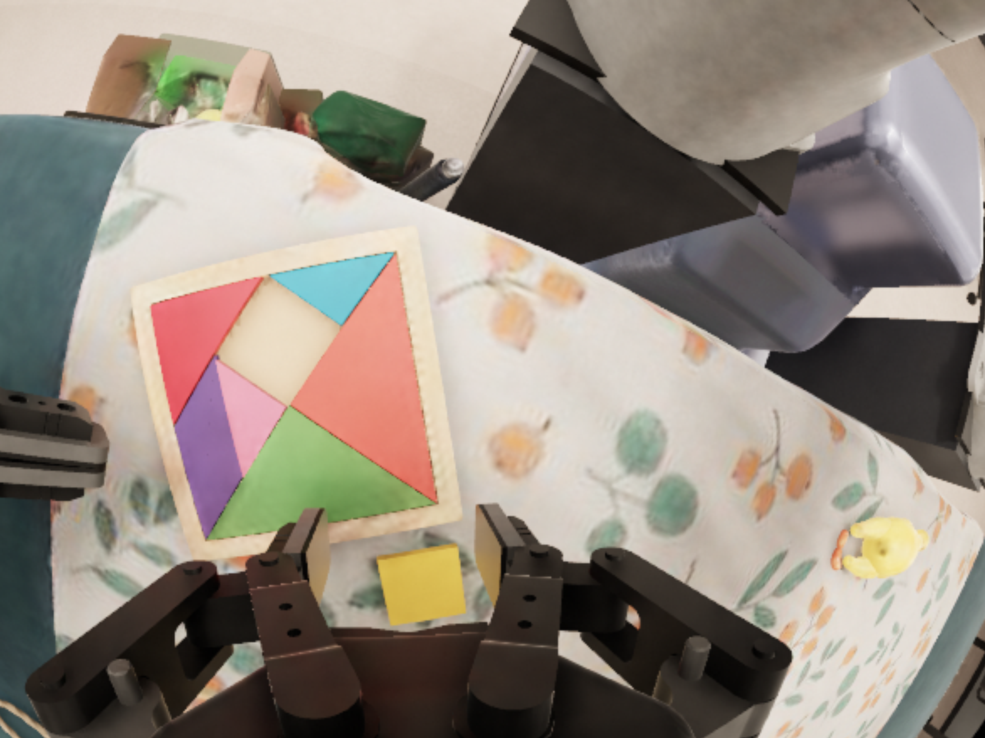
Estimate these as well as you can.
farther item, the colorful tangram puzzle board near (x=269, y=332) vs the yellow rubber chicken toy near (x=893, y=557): yellow rubber chicken toy
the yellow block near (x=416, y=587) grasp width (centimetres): 3.5
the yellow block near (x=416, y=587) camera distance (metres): 0.202
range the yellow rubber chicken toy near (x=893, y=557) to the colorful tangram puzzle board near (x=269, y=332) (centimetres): 41.1
